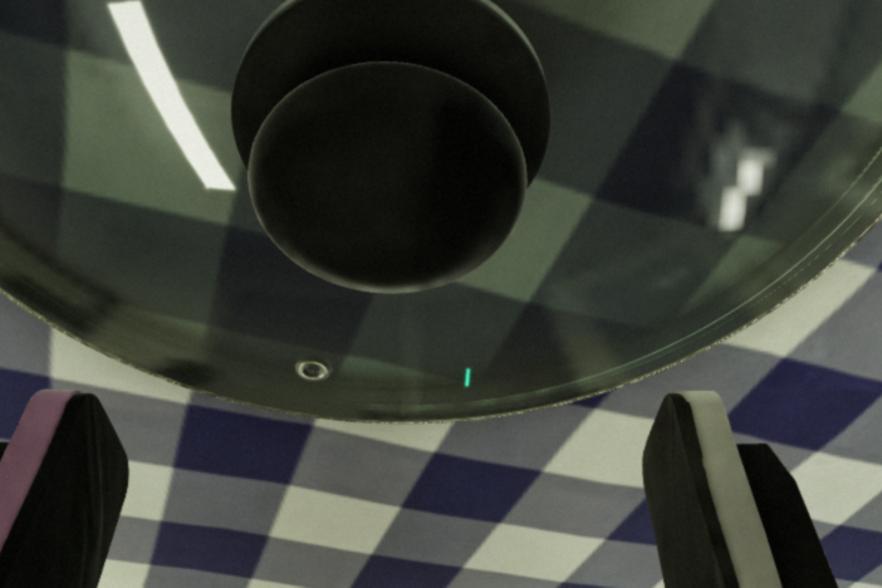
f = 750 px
L/R offset from the gripper to the surface at (473, 579) = Right: 2.5 cm
the surface at (261, 411) lateral offset from jaws = Left: 5.1 cm
the surface at (206, 441) horizontal offset from tool tip = Left: 7.3 cm
